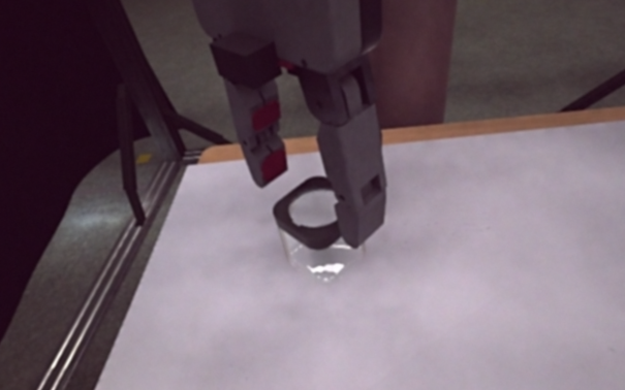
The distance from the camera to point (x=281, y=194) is 52.2 cm.
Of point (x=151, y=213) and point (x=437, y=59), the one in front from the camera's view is point (x=437, y=59).
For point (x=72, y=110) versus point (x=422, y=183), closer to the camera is point (x=422, y=183).
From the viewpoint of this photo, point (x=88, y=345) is 111.9 cm away.
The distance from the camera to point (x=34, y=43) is 151.3 cm.
